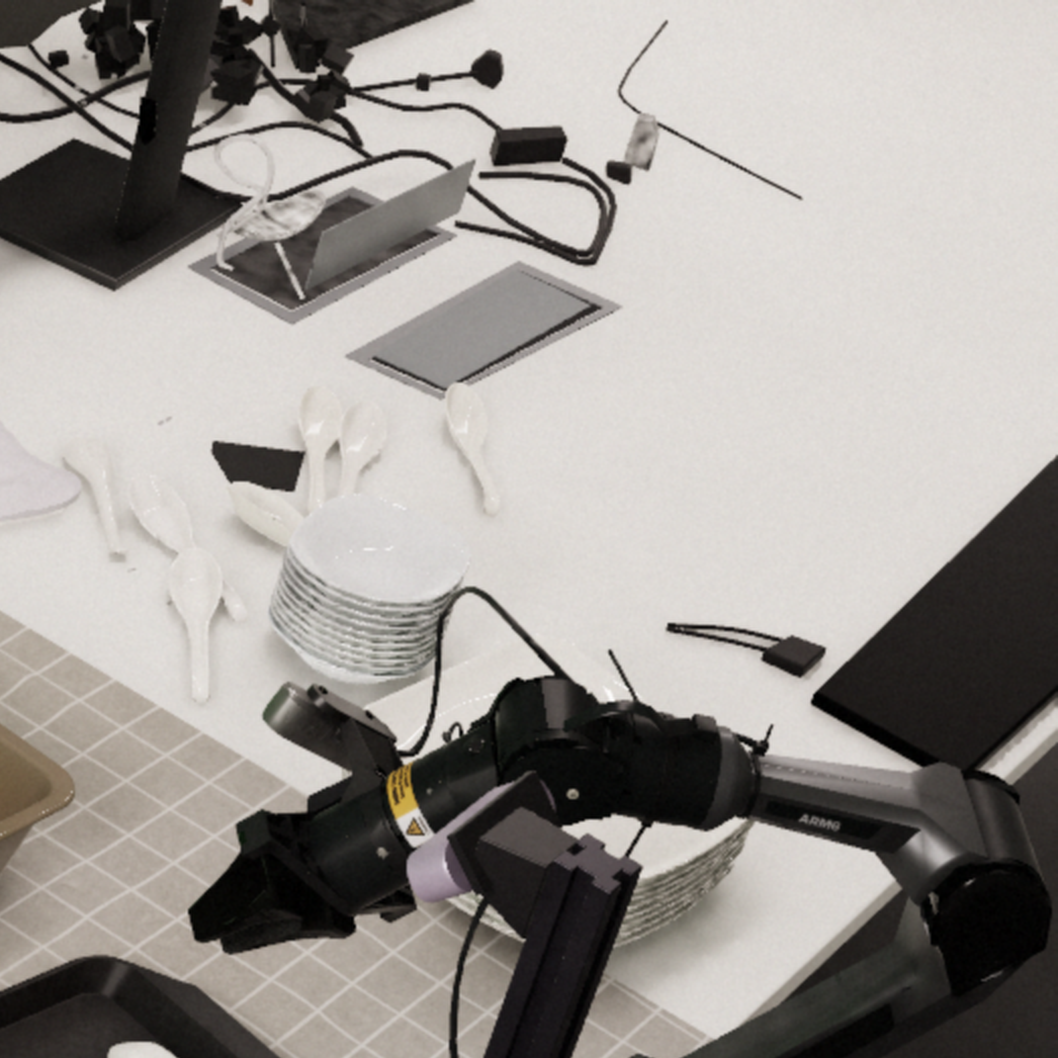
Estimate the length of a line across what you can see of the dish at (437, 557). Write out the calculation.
True span ≈ 12.6 cm
Edges: (299, 522), (458, 582)
Span in the image = √((458 - 299)² + (582 - 522)²) = 170 px
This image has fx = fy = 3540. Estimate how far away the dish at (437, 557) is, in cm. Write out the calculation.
Distance = focal length × true span / span in the image = 3540 × 12.6 / 170 = 262.4 cm
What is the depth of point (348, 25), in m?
3.496
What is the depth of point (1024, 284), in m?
3.417
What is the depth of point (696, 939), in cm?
244.0
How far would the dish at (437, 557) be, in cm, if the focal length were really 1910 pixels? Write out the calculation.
Distance = focal length × true span / span in the image = 1910 × 12.6 / 170 = 141.6 cm
